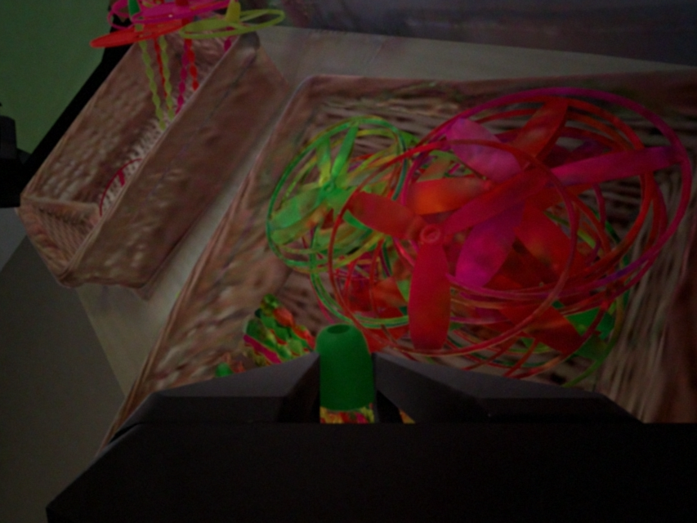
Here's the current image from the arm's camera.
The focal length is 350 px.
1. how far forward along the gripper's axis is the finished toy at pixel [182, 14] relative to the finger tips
approximately 317 millimetres
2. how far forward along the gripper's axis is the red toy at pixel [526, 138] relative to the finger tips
approximately 99 millimetres
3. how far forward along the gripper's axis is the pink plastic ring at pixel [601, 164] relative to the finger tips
approximately 65 millimetres
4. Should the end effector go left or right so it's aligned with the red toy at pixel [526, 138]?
right
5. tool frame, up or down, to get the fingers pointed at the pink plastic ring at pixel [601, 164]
up
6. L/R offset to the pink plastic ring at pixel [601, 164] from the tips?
right 127 millimetres
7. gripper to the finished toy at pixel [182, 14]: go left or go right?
left
